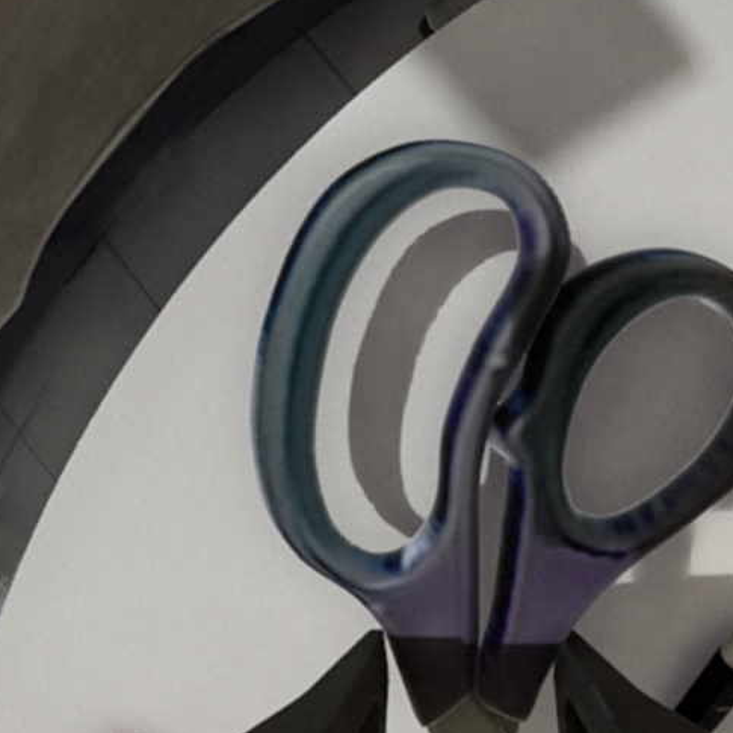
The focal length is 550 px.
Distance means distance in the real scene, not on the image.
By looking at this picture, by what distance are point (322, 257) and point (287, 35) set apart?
833mm

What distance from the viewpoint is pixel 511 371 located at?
0.08 meters

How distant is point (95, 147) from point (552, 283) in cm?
66.7

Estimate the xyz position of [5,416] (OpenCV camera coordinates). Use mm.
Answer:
(-804, 50, 1057)

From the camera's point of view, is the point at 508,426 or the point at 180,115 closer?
the point at 508,426

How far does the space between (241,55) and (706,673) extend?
2.807 ft

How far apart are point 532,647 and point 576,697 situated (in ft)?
0.04

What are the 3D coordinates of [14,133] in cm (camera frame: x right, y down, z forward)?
(-33.4, -23.4, 42.6)

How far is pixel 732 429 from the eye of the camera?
3.01 inches

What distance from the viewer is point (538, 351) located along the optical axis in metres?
0.08

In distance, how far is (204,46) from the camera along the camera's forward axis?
558 mm

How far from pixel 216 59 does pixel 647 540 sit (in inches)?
31.65

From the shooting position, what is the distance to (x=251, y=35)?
68.0 cm

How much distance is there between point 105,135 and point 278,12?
11.10 inches

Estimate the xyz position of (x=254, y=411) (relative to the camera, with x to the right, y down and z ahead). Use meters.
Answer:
(-0.018, 0.007, 0.087)

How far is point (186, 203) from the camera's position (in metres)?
0.88

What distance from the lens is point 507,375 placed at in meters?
0.08

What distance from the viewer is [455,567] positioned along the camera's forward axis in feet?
0.28

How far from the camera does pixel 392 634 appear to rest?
93 mm
